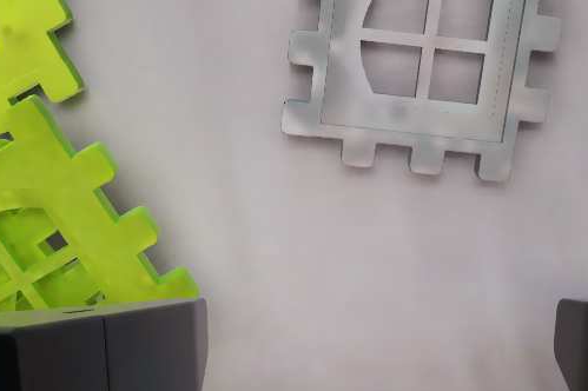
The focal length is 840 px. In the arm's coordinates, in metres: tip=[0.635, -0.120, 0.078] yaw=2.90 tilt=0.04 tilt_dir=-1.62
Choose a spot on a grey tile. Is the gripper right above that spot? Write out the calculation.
Grey tile: at (398, 117)
Spot straight below the gripper: (366, 252)
Gap right in the picture ~ 0.006 m
Gap up in the picture ~ 0.030 m
Picture right, in the arm's axes = (cos(yaw), sin(yaw)) = (cos(2.90), sin(2.90)) = (-0.971, 0.239)
Picture up, in the arm's axes = (-sin(yaw), cos(yaw)) = (-0.239, -0.971)
Move = gap right * picture right + gap up * picture up = 0.006 * (-0.971, 0.239) + 0.030 * (-0.239, -0.971) = (-0.013, -0.028) m
Target = tip + move = (0.635, -0.120) + (-0.013, -0.028) = (0.622, -0.148) m
Distance to move = sqrt((-0.013)**2 + (-0.028)**2) = 0.031 m
Lined up (within 0.02 m)? 0.031 >= 0.02, so no
